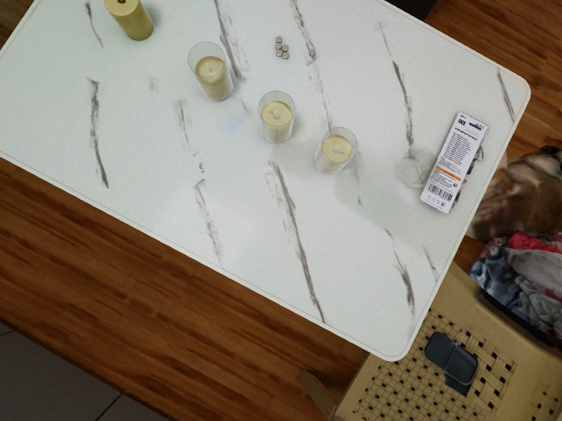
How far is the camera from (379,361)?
3.011 feet

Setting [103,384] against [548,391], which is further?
[103,384]

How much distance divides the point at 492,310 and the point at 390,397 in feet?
1.124

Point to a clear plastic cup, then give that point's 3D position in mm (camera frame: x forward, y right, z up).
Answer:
[420,170], at (613, 239, 69)

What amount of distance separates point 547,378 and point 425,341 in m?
0.333

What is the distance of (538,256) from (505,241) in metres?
0.132

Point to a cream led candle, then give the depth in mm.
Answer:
[341,144], 547 mm

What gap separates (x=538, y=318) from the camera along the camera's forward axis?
114.3 centimetres

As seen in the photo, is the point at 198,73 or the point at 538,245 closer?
the point at 198,73

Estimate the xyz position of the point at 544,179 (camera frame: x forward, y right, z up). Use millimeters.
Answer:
(1243, 932, 110)

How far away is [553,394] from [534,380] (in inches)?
2.43

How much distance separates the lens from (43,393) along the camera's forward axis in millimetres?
1063

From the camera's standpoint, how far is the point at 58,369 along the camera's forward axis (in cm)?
119.2

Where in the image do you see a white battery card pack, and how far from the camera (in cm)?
(444,193), 59.7 cm

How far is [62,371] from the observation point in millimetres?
1193

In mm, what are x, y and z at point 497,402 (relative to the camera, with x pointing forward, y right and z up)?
(915, 550, -486)

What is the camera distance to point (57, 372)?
1.179 metres

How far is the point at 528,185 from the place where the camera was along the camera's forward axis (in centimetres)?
119.5

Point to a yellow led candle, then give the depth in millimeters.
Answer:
(132, 11), 549 millimeters

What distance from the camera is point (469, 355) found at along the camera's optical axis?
0.910m

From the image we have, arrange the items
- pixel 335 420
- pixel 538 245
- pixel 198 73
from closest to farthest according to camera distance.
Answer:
pixel 198 73 → pixel 335 420 → pixel 538 245
